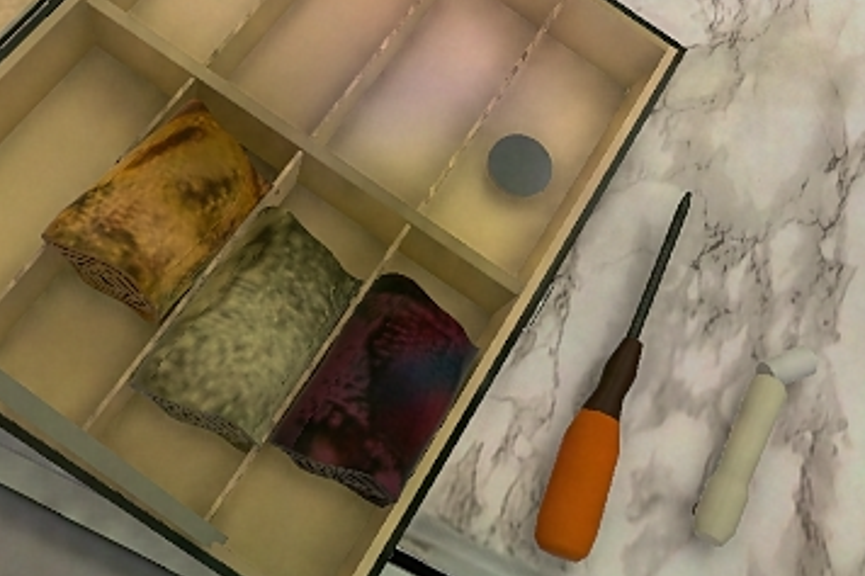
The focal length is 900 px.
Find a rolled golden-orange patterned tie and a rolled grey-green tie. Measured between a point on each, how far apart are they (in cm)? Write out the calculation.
Rolled golden-orange patterned tie: at (154, 249), depth ≈ 35.0 cm
Rolled grey-green tie: at (297, 302), depth ≈ 35.8 cm
Gap across the image ≈ 5.8 cm
Depth gap = 35.8 − 35.0 = 0.8 cm
Total distance = √(gap across the image² + depth gap²) = √(5.8² + 0.8²) = 5.9 cm
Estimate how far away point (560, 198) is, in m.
0.470
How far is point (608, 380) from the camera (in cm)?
42.8
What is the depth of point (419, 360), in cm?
35.9
